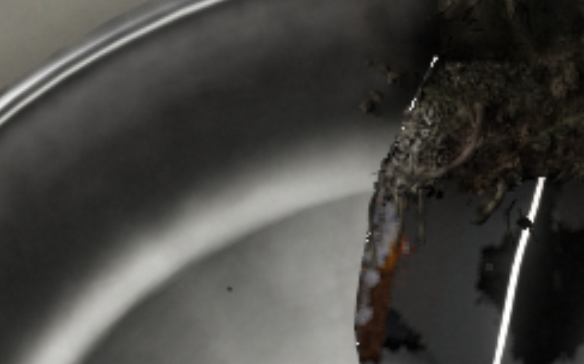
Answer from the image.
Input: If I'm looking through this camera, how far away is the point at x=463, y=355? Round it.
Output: 19 cm
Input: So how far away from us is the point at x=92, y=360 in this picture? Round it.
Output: 19 cm
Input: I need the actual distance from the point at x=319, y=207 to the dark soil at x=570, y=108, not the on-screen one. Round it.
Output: 4 cm
